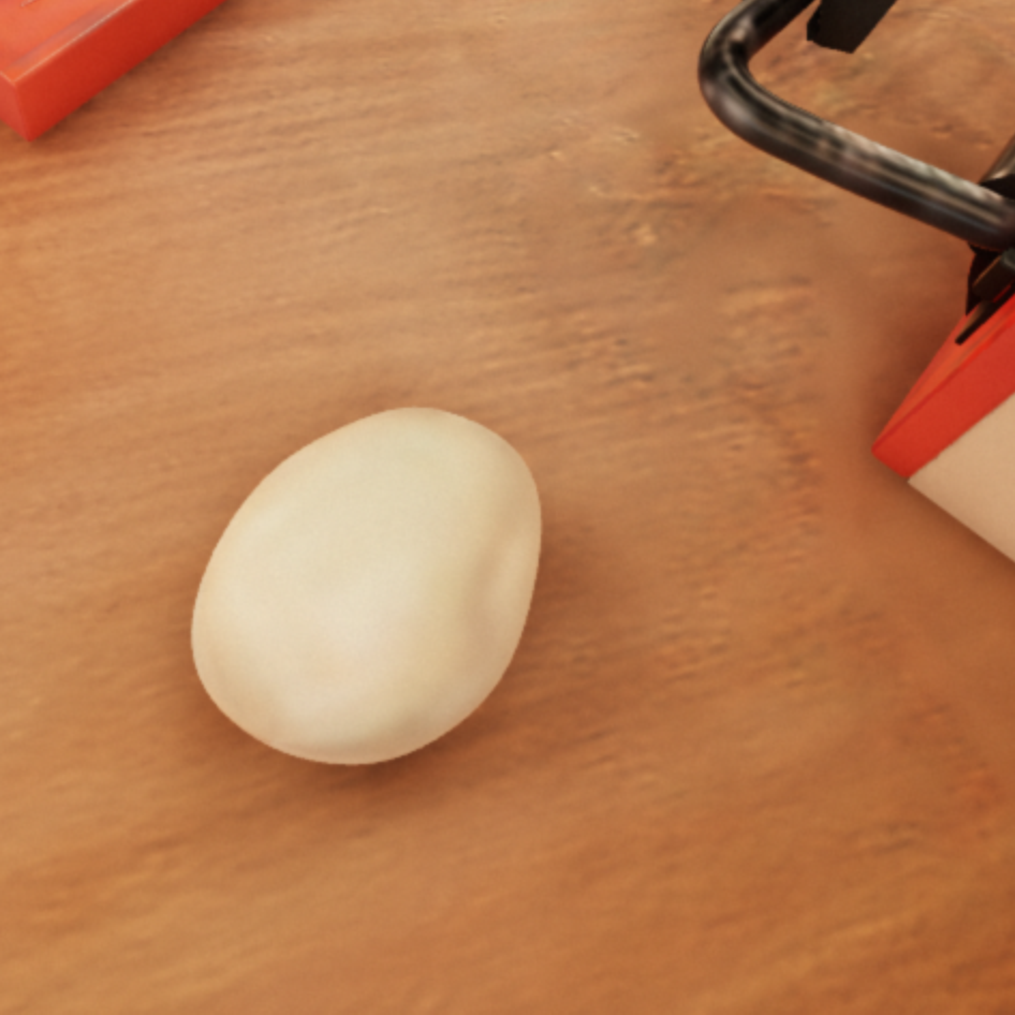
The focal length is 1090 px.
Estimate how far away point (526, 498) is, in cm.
15.5
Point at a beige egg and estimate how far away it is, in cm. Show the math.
Position in the image: (303, 623)
Endpoints: (301, 757), (440, 410)
Size in the image = √((440 − 301)² + (757 − 410)²) = 374 px
Physical size ≈ 5.1 cm
Distance = focal length × physical size ÷ size in the image = 1090 × 5.1 ÷ 374 = 14.9 cm
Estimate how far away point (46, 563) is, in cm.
16.9
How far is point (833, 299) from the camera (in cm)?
21.5
